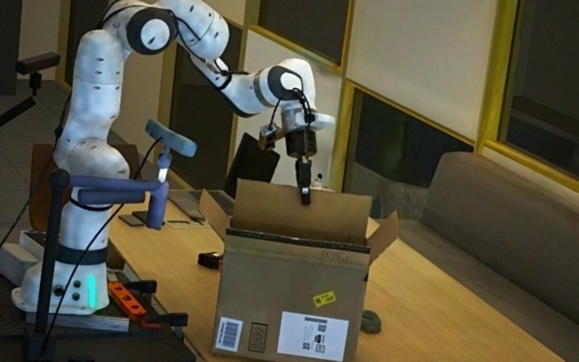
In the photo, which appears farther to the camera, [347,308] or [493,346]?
[493,346]

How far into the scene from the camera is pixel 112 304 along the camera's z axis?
350.8cm

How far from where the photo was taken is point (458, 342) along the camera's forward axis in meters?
3.660

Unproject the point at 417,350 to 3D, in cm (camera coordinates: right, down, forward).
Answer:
(31.0, 41.1, 356.8)

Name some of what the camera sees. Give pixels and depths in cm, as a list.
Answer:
- brown cardboard box [283, 311]: 333.9 cm
- spirit level [127, 305]: 345.2 cm

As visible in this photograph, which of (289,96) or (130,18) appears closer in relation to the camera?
(130,18)

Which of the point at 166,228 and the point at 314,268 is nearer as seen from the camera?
the point at 314,268

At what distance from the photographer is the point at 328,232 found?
3.501 metres

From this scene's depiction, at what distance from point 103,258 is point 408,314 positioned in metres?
0.880

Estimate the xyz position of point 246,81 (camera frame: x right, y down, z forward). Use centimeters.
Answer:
(-10.2, -23.9, 352.0)

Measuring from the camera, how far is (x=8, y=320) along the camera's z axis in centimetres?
332.8

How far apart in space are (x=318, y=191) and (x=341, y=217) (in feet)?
0.276

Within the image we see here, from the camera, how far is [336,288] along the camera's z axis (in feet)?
10.887

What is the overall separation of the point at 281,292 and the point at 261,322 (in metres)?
0.086

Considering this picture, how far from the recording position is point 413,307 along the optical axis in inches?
152.50

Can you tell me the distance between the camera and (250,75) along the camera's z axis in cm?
352.9

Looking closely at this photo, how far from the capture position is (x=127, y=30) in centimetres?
322.0

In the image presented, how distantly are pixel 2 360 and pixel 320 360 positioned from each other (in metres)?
0.721
